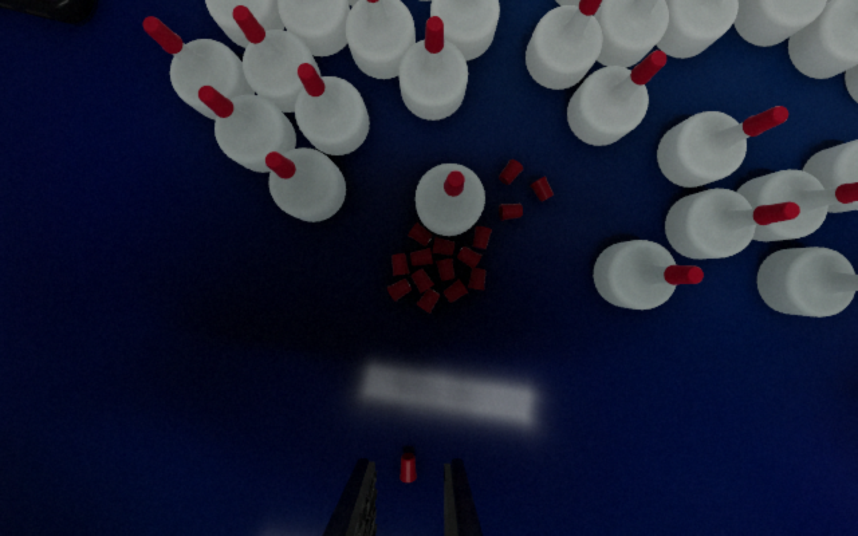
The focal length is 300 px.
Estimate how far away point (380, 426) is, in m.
0.150
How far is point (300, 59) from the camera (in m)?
0.139
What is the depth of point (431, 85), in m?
0.138
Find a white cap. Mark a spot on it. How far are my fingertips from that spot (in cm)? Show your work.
Where the fingertips would meet: pixel (410, 496), depth ≈ 10.2 cm
White cap: pixel (393, 35), depth ≈ 13.9 cm
Ahead = object depth − fingertip depth = 13.9 − 10.2 = 3.7 cm
Right of the fingertips ≈ -1.0 cm
Down from the fingertips ≈ -18.7 cm
Straight-line distance = √(ahead² + right² + down²) = √(3.7² + (-1.0)² + (-18.7)²) = 19.1 cm
